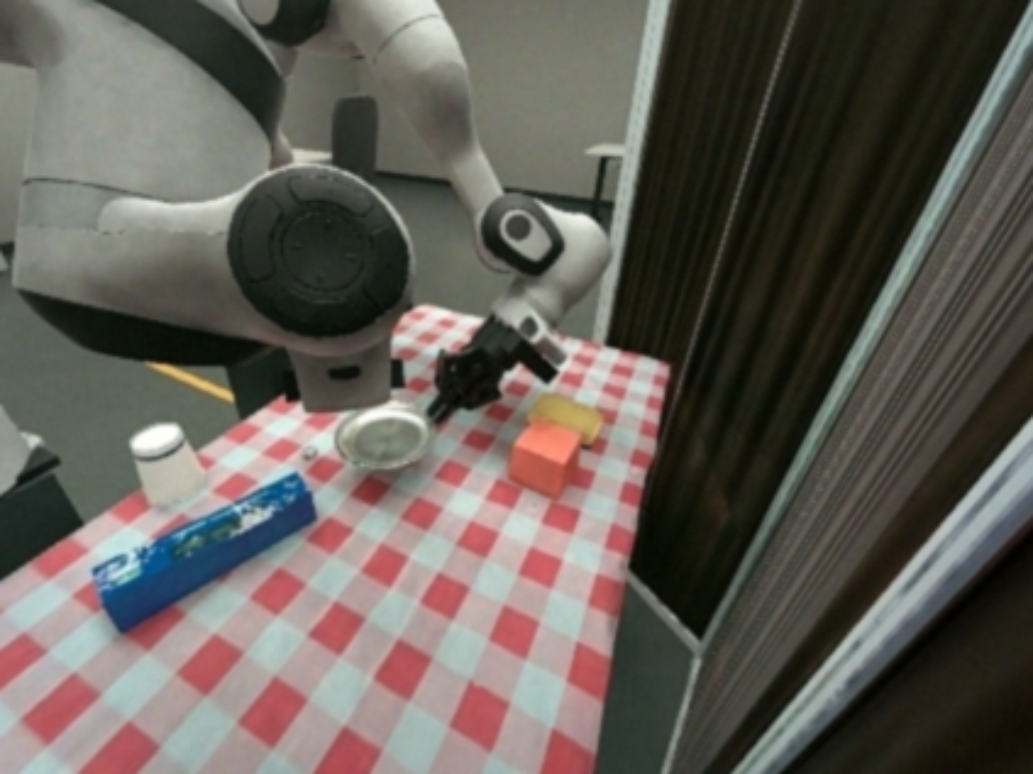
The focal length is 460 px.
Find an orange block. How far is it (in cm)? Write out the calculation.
Location: (553, 470)
Edges: (533, 490), (557, 425)
Span in the image = sqrt((557 - 533)^2 + (490 - 425)^2) = 69 px
Real span ≈ 9.4 cm
Depth = focal length * real span / span in the image = 460 * 9.4 / 69 = 62.7 cm
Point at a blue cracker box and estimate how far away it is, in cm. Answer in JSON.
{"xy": [137, 599], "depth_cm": 44.3}
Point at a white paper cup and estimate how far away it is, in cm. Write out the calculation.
Location: (181, 470)
Edges: (158, 422), (180, 502)
Span in the image = sqrt((180 - 158)^2 + (502 - 422)^2) = 83 px
Real span ≈ 10.6 cm
Depth = focal length * real span / span in the image = 460 * 10.6 / 83 = 58.7 cm
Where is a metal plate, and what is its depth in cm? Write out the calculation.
Location: (387, 443)
Edges: (337, 450), (432, 422)
Span in the image = sqrt((432 - 337)^2 + (450 - 422)^2) = 99 px
Real span ≈ 13.4 cm
Depth = focal length * real span / span in the image = 460 * 13.4 / 99 = 62.3 cm
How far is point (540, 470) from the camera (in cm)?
60.1
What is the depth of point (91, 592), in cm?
48.0
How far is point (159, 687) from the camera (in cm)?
41.0
